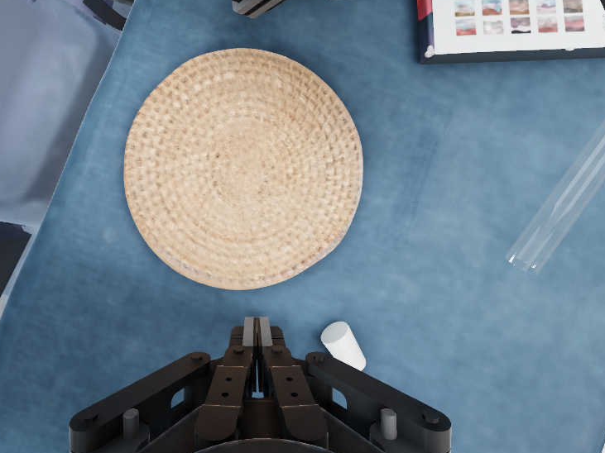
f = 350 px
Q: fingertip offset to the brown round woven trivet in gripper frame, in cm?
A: right by 0.2 centimeters / up by 10.0 centimeters / forward by 3.7 centimeters
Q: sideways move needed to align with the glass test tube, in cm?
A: right by 22.2 centimeters
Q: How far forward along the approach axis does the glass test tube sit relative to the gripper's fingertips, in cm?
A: 4.2 centimeters
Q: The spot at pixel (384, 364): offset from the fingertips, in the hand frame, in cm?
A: right by 8.7 centimeters / down by 3.8 centimeters / forward by 4.3 centimeters
